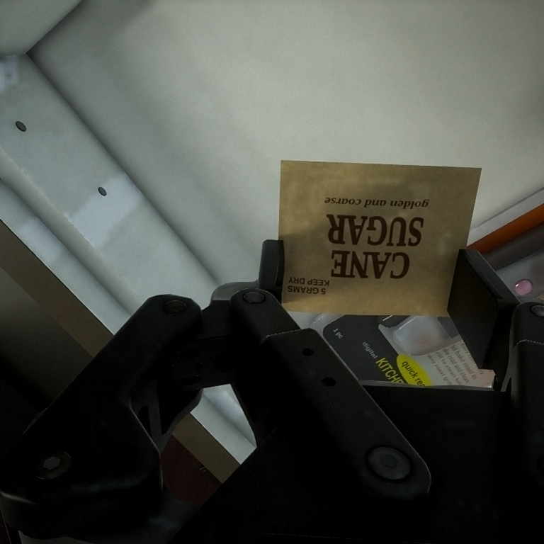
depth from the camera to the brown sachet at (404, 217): 0.15 m
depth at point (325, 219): 0.15 m
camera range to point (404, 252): 0.16 m
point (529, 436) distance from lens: 0.08 m
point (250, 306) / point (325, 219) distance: 0.05 m
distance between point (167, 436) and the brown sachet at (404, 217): 0.09 m
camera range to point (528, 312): 0.12 m
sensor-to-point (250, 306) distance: 0.12 m
